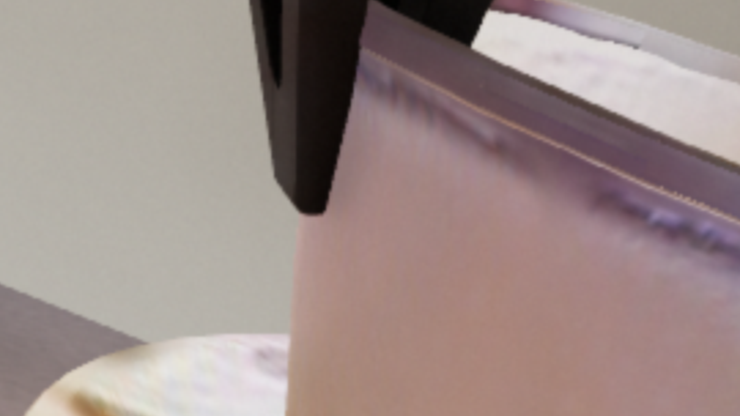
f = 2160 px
**Question:** Can you tell if the spot at (533, 376) is more than 10 centimetres away from the camera?
**Answer:** yes

**Question:** nearer the camera? the spot at (272, 47) or the spot at (253, 357)
**Answer:** spot at (272, 47)

**Question:** Compute the norm of the vector from the spot at (634, 28) to the spot at (272, 47). (in centimeters) Just the number.
**Answer:** 9.3

